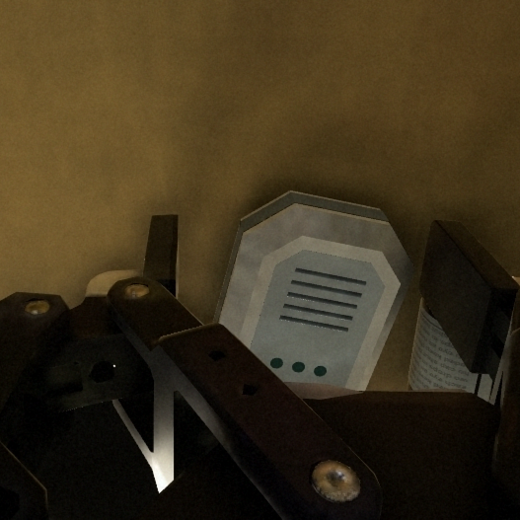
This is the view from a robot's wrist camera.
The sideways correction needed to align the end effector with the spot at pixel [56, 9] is 61 mm to the left.
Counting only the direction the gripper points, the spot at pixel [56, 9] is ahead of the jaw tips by 5 mm.
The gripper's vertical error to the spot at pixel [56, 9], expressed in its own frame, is 58 mm up.
